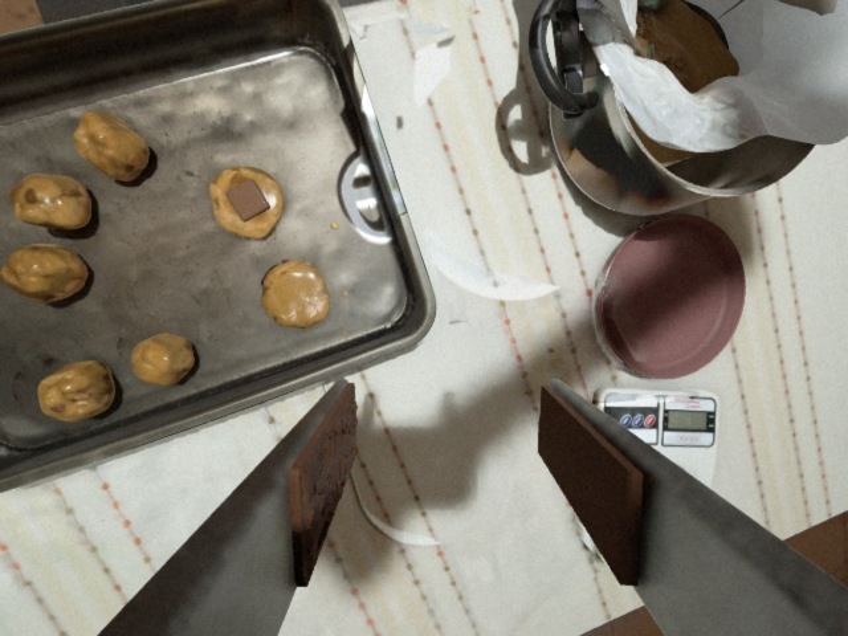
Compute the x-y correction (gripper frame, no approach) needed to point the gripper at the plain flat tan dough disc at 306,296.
To center the plain flat tan dough disc at 306,296 on the tool axis, the gripper moves 118 mm to the left and 25 mm up.

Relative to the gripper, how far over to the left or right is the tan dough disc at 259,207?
Close to 152 mm to the left.

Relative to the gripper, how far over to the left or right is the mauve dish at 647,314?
Close to 247 mm to the right.

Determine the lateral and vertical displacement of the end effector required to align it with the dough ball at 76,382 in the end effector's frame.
Move 289 mm to the left and 40 mm down.

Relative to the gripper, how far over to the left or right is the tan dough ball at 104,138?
Close to 245 mm to the left.

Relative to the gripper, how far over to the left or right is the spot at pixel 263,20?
Close to 136 mm to the left.

